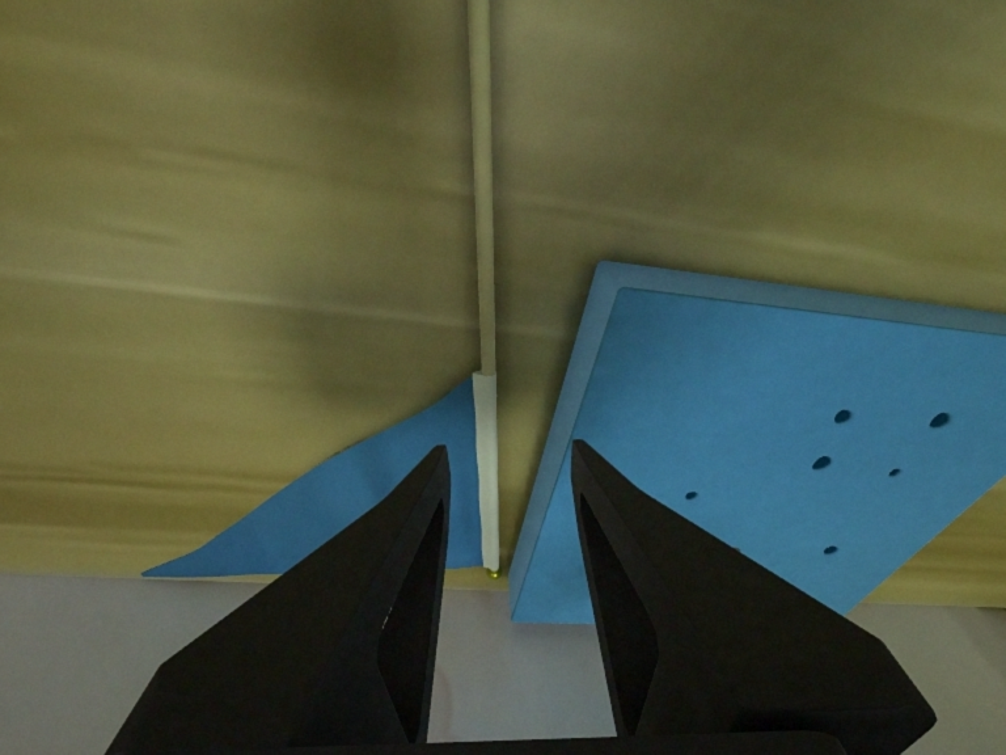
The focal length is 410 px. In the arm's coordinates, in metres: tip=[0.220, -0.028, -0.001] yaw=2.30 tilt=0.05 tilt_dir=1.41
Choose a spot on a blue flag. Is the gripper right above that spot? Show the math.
Blue flag: at (311, 519)
Going straight down, the gripper lands at: (501, 357)
Error right in the image ~ -0.102 m
Error up in the image ~ -0.089 m
Image right, in the arm's axes = (cos(yaw), sin(yaw)) = (cos(2.30), sin(2.30)) = (-0.666, 0.746)
Image up, in the arm's axes = (-sin(yaw), cos(yaw)) = (-0.746, -0.666)
Move = error right * image right + error up * image up = -0.102 * (-0.666, 0.746) + (-0.089) * (-0.746, -0.666) = (0.134, -0.017) m
Target = tip + move = (0.220, -0.028) + (0.134, -0.017) = (0.354, -0.045) m
Distance to move = sqrt(0.134**2 + (-0.017)**2) = 0.135 m
Lined up (within 0.02 m)? 0.135 >= 0.02, so no
